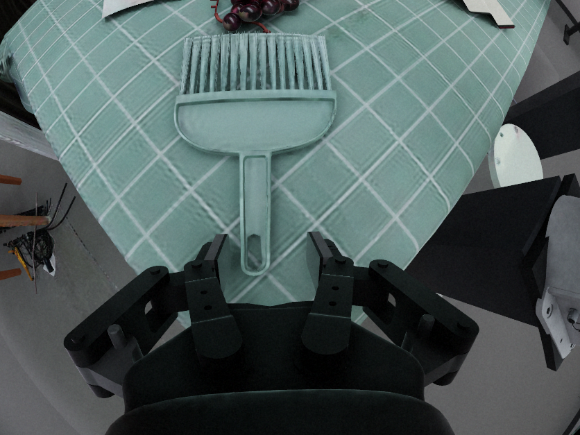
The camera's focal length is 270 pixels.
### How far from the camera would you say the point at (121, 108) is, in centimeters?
17.5 cm

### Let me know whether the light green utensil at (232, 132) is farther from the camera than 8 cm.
yes

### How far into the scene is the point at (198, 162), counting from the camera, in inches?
7.0 in

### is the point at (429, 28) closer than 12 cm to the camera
no

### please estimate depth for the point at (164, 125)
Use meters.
0.178 m

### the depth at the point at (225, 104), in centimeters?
17.7 cm

